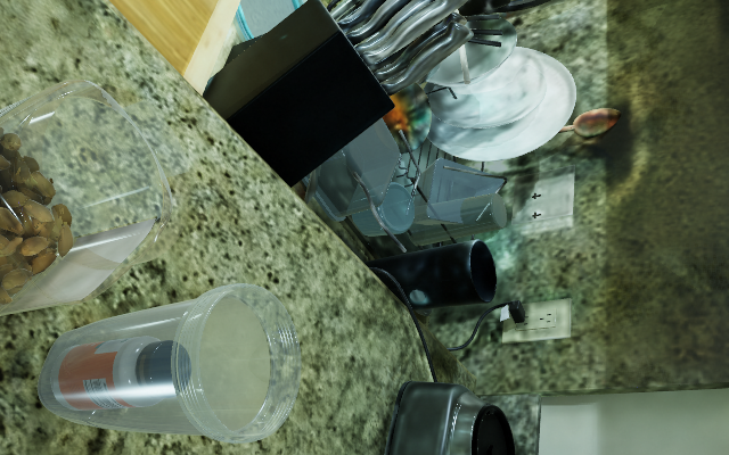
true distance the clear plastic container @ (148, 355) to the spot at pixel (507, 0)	137.2 cm
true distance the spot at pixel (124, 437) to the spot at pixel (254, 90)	40.2 cm
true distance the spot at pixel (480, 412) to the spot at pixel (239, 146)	44.0 cm
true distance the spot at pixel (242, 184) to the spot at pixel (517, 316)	58.4 cm
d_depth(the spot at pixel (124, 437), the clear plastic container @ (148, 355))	13.9 cm
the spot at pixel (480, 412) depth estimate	91.7 cm
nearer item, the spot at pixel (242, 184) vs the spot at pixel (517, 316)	the spot at pixel (242, 184)
